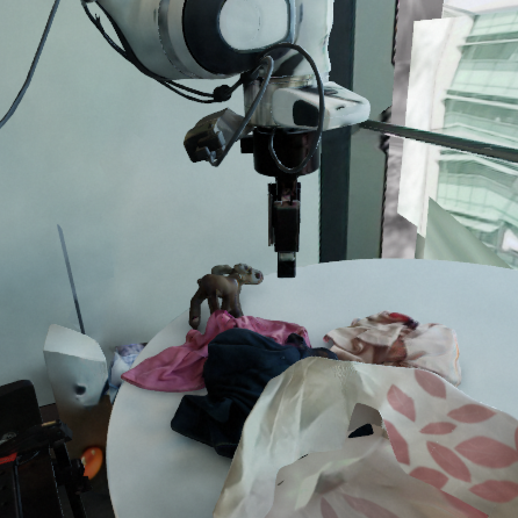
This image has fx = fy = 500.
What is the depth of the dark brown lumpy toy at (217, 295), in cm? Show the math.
Real span: about 10.1 cm
Edges: (197, 284), (241, 308)
Span in the image = sqrt((241 - 197)^2 + (308 - 284)^2) = 50 px
Distance = focal length * real span / span in the image = 500 * 10.1 / 50 = 101.0 cm
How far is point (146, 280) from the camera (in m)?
1.895
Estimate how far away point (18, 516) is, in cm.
56.4
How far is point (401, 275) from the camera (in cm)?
110.7
